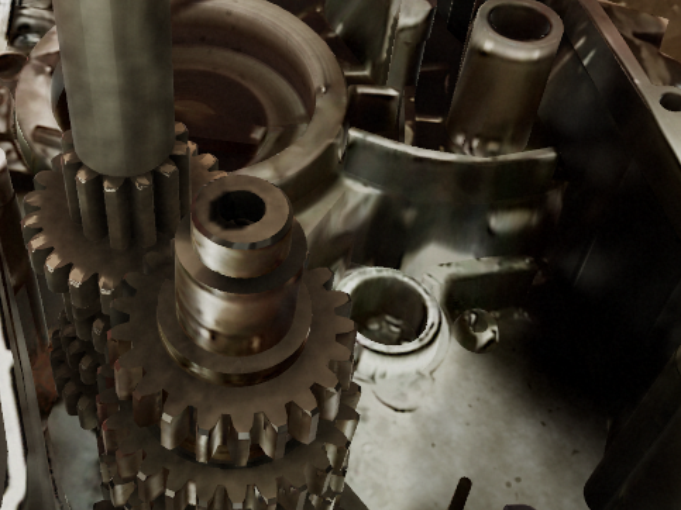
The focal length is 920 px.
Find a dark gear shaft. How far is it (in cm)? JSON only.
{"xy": [223, 413], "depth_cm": 14.6}
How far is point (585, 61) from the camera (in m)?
0.271
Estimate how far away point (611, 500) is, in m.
0.238
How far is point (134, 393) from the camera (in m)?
0.149
